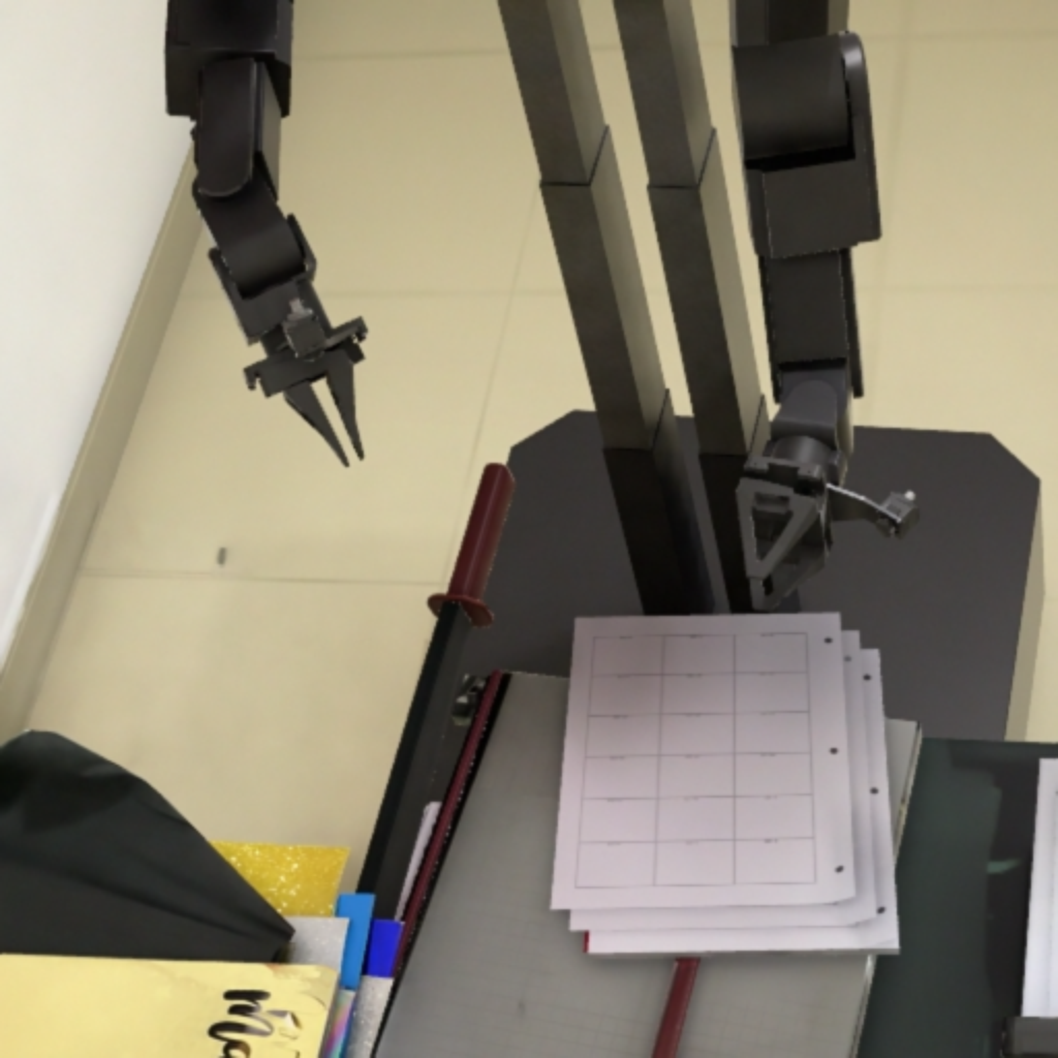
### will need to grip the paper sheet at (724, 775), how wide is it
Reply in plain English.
Maybe 0.22m.

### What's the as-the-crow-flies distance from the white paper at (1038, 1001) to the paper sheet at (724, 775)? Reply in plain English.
Estimated: 0.30m.

